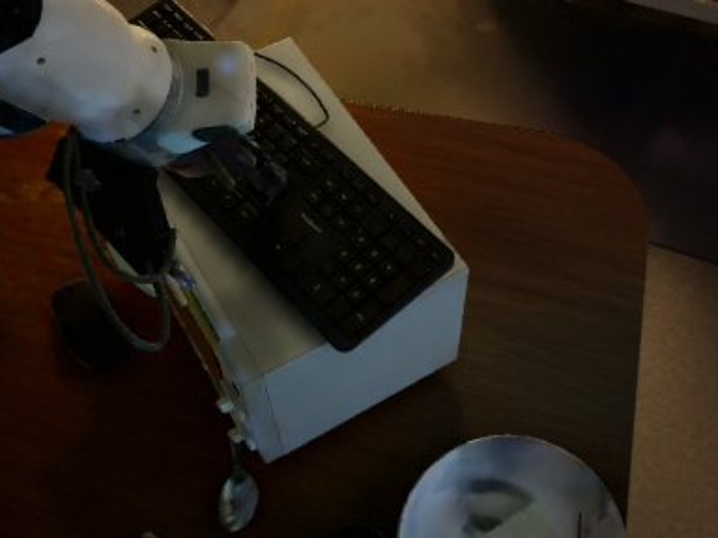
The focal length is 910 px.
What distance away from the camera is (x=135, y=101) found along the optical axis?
0.613m

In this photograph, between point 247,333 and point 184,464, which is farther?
point 184,464

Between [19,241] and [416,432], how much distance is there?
53.1cm

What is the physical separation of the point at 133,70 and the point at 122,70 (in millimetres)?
12

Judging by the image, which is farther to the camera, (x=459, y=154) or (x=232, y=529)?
(x=459, y=154)

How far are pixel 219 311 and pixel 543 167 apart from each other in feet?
1.699

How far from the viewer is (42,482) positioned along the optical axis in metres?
0.939

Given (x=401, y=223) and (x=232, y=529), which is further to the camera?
(x=232, y=529)

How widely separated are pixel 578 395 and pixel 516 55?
1503mm

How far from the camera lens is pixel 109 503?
92.5 centimetres

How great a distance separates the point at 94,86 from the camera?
1.889 feet

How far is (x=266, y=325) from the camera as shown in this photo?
0.797 meters

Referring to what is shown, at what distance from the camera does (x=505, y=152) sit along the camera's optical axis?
115.9cm

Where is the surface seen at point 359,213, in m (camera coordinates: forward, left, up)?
(0.826, -0.001, 0.050)

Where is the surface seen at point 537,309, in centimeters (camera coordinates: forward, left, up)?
(103.2, -20.4, -4.6)

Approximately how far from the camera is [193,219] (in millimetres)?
861

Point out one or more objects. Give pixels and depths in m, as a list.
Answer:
- spoon (240, 510): 0.914 m

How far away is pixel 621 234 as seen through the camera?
108.4cm
